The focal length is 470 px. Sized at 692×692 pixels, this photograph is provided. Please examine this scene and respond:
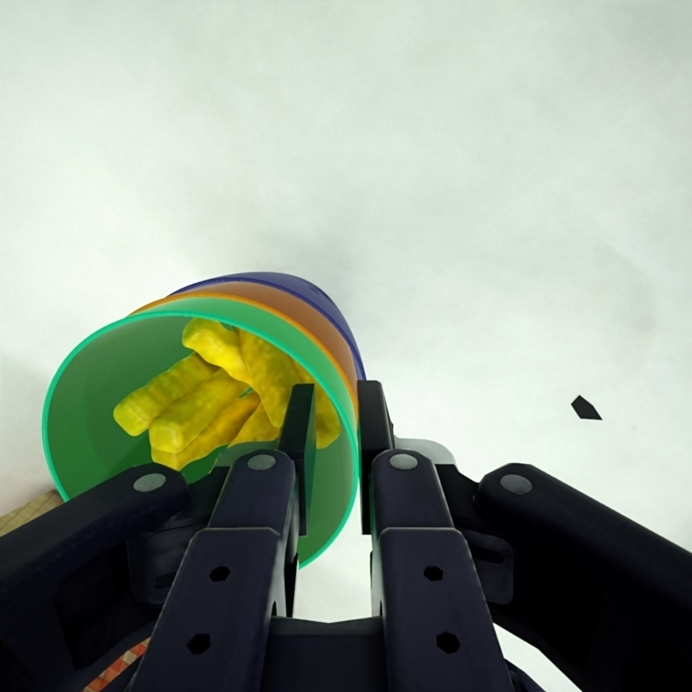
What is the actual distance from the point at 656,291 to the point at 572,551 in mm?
191

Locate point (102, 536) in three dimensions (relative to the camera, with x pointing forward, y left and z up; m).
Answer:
(0.071, 0.037, -0.029)

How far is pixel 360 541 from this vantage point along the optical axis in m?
0.26

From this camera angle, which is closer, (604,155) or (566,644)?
(566,644)

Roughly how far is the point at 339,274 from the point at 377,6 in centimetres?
10.4

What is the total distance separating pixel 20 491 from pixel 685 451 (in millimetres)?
351

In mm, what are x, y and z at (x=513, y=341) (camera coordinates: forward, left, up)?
(224, -80, 2)

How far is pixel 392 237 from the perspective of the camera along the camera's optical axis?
0.21 meters

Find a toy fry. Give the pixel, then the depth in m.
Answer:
(163, 428), 0.137 m

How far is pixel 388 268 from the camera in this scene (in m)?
0.21

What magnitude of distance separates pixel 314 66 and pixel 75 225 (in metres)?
0.12

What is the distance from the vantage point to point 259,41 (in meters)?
0.18

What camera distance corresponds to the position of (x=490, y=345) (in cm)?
22.5

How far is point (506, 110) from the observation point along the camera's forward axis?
0.19 meters

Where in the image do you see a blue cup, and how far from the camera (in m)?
[271,280], 0.137 m

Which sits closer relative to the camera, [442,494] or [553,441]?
[442,494]

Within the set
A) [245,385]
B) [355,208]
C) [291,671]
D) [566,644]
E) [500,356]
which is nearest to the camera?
[291,671]

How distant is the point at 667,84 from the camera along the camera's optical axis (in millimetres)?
189

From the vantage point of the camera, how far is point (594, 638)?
0.07m
